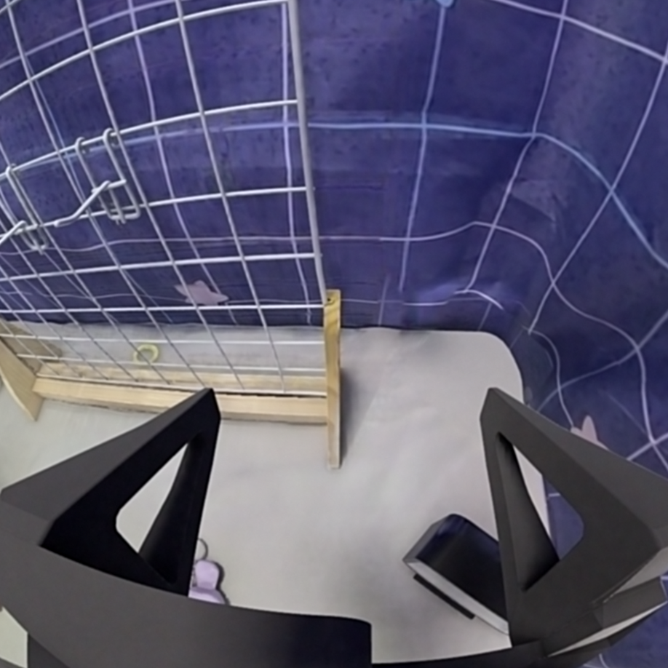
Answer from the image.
closer: point column 283, row 405 or point column 586, row 455:
point column 586, row 455
the white wire grid rack at column 38, row 376 depth from viewpoint:
42 centimetres
depth reading for point column 647, row 321:
20 centimetres
depth reading for point column 177, row 410:
9 centimetres
spatial distance point column 647, row 321 to the white wire grid rack at column 38, row 376:
72 centimetres
